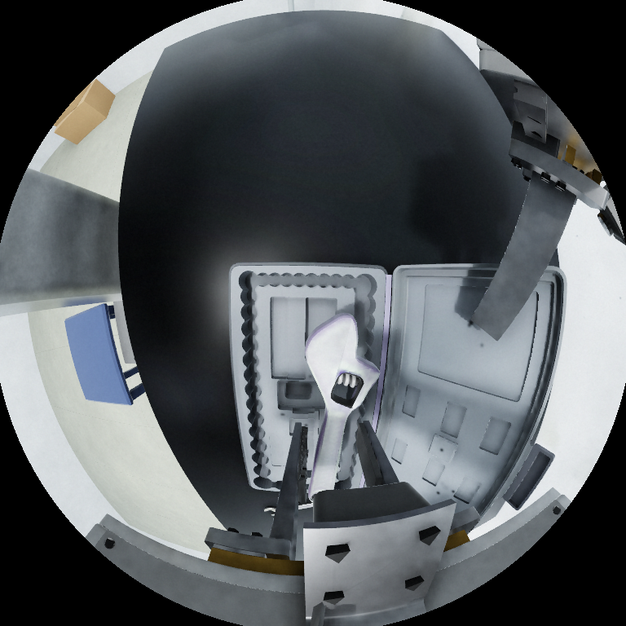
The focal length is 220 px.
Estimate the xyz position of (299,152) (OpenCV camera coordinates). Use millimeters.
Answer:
(-13, -152, 170)

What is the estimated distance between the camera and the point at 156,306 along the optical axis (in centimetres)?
18.6

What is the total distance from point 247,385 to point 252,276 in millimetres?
96

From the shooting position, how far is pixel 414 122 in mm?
164

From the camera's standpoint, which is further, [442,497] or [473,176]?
[473,176]

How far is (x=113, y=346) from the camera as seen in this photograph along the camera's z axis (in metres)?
0.471

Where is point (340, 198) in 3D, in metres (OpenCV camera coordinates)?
(0.024, -0.101, 0.176)

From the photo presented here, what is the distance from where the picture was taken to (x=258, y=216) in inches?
6.99

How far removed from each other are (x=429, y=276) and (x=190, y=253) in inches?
8.04

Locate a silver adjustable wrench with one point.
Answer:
(335, 365)

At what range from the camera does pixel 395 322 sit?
0.166 metres

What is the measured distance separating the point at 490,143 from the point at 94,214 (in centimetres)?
54.0

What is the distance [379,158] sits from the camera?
6.73 inches

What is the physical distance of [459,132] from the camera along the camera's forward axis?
0.536 ft

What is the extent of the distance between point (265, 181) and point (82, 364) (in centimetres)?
89.3

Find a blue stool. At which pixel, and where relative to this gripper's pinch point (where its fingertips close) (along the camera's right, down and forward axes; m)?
[89, 364], offset (-0.786, 0.102, 0.343)

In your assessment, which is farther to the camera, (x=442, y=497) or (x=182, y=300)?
(x=182, y=300)

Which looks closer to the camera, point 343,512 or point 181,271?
point 343,512

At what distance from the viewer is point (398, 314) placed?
16.5 cm
